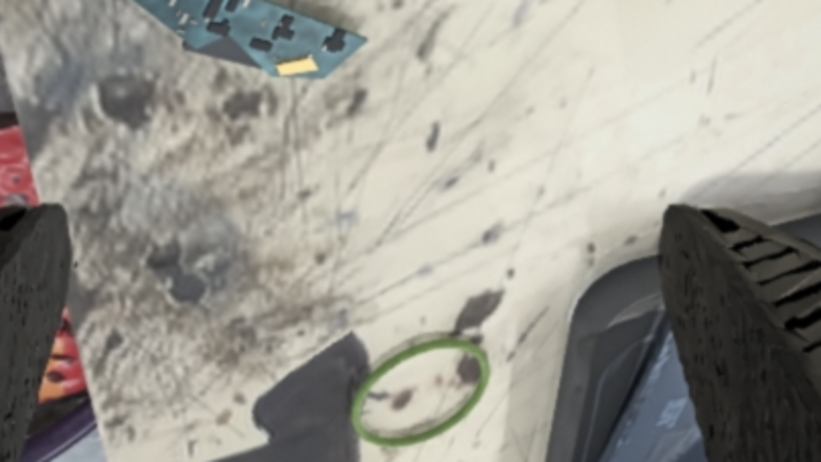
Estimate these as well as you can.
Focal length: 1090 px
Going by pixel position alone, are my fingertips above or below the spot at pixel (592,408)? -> above
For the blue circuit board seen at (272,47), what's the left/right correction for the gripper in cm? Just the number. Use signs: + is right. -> -1.2
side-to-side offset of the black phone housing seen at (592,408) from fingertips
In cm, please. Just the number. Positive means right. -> +4.2
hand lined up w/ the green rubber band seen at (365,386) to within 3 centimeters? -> nope
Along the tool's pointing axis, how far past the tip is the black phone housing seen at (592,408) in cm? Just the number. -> 4.4
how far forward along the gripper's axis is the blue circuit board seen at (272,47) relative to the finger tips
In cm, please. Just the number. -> 2.2
